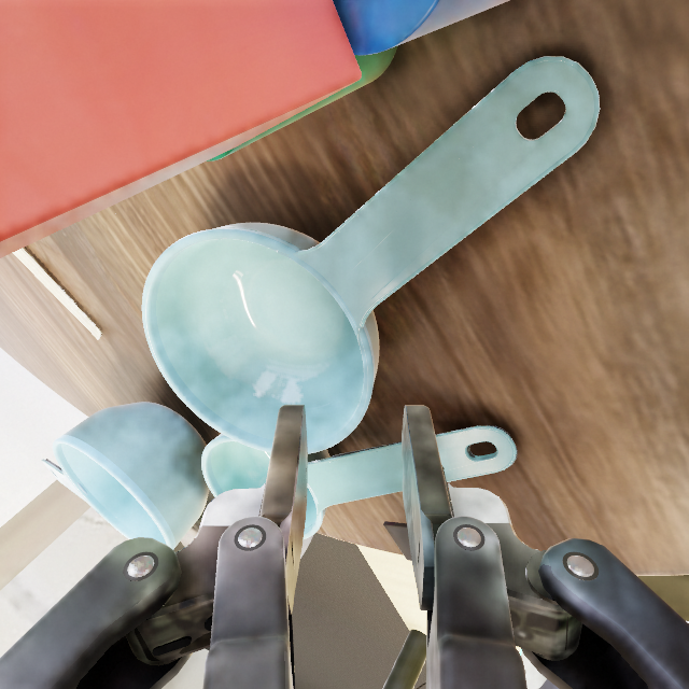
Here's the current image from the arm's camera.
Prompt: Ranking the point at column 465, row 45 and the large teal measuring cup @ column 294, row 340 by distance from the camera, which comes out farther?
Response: the large teal measuring cup @ column 294, row 340

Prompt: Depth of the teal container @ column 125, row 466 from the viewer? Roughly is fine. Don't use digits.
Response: twenty-six centimetres

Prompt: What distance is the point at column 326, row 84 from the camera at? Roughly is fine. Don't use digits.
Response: seven centimetres

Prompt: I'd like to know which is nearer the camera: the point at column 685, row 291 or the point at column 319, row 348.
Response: the point at column 685, row 291

